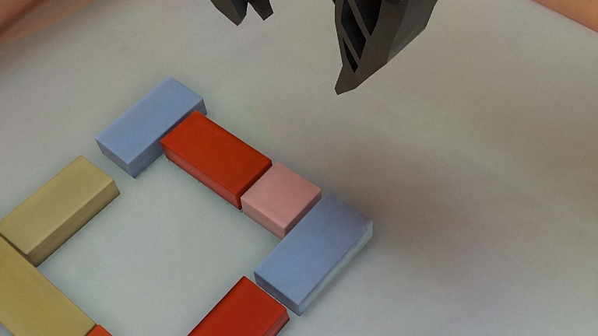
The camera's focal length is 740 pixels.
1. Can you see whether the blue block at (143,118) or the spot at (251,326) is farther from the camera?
The blue block at (143,118)
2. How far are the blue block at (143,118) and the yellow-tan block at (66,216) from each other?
70 millimeters
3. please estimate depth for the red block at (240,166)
385 millimeters
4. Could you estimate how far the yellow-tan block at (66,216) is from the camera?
377 millimeters
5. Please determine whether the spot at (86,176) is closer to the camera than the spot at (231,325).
No
